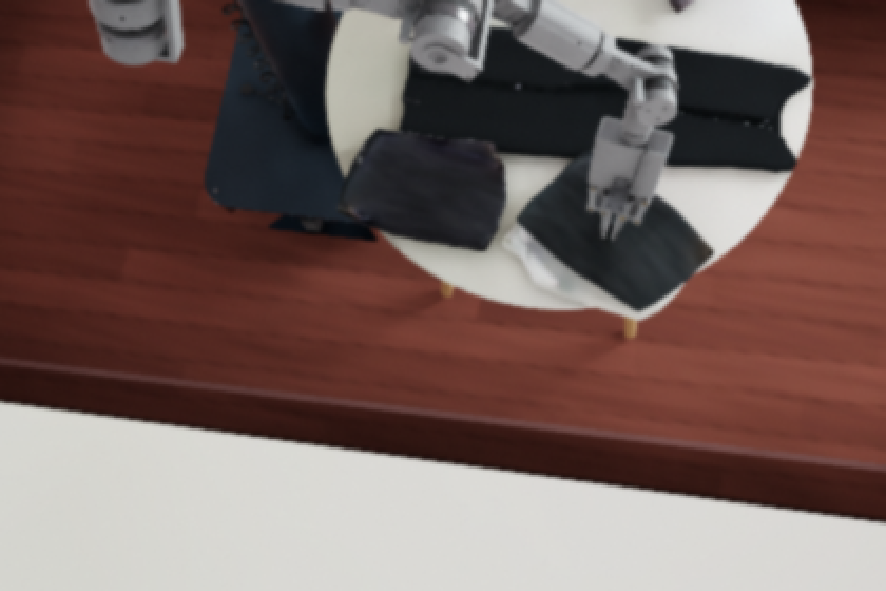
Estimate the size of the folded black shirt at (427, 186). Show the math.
Real span ≈ 26.2 cm
Edge pixels: (348, 173), (505, 200)
Span in pixels = √((505 − 348)² + (200 − 173)²) = 159 px
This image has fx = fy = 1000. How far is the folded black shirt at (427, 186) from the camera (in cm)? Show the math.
Distance from the camera = focal length × real span / span in pixels = 1000 × 26.2 / 159 = 164.8 cm
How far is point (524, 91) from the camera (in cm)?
168.3
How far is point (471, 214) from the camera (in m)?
1.590
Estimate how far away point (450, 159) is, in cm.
162.7
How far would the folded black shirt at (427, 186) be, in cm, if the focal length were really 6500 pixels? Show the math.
Distance from the camera = focal length × real span / span in pixels = 6500 × 26.2 / 159 = 1071.1 cm
